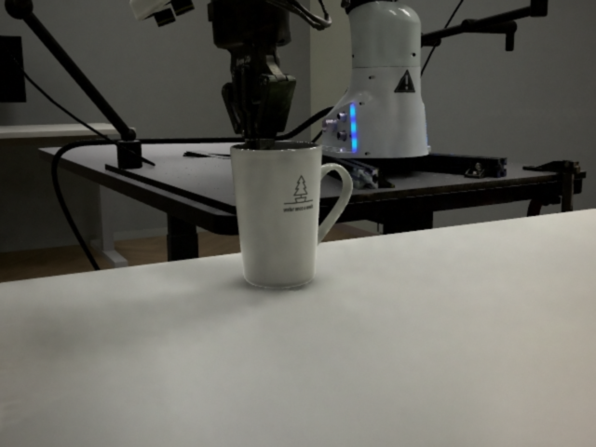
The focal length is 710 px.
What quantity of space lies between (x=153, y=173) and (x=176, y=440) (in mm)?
875

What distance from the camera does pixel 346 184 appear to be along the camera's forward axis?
69.2cm

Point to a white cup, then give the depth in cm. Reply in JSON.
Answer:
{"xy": [274, 242], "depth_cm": 63.4}

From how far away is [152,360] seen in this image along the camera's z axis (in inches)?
19.06

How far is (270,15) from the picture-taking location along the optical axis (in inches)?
25.26

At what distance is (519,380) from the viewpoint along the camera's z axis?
17.50 inches

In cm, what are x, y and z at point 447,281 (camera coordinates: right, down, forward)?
(14.1, 5.5, 66.6)

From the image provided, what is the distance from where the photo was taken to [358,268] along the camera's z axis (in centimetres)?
71.7

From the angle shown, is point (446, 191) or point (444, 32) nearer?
point (446, 191)

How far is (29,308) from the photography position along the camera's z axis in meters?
0.602

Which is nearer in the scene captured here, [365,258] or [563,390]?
[563,390]

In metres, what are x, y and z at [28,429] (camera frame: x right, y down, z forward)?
(-0.148, 0.114, 0.389)

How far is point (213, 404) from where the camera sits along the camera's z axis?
1.367 ft

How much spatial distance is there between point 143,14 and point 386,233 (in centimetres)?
56.5

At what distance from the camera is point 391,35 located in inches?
42.57

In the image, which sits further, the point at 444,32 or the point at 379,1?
the point at 444,32

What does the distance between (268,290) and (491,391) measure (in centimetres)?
26.4

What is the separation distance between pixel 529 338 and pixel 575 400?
0.340ft
